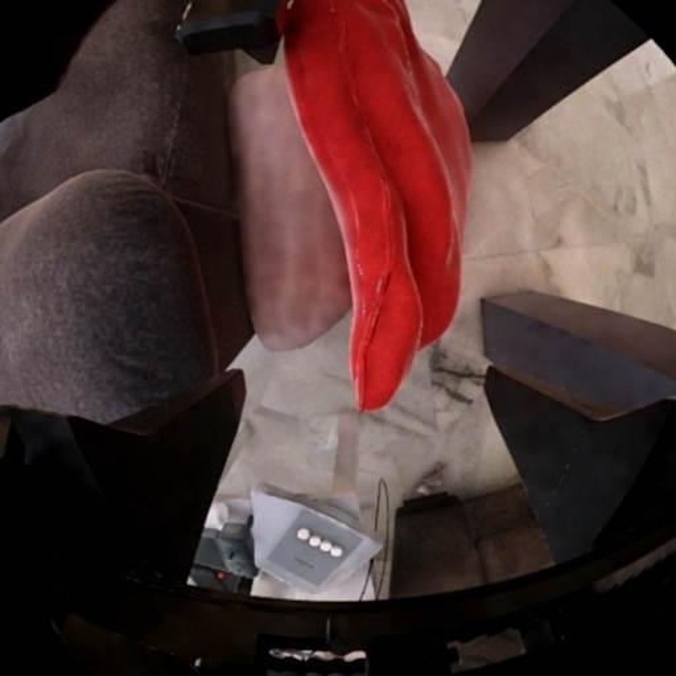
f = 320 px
- sensor-to-spot at column 350, row 531 distance (inches): 16
- the red pillow at column 363, row 106 distance from viewpoint (inches): 6
- camera range to the spot at column 219, row 468 (inches): 3
- the spot at column 491, row 243 range from camera (inches): 26
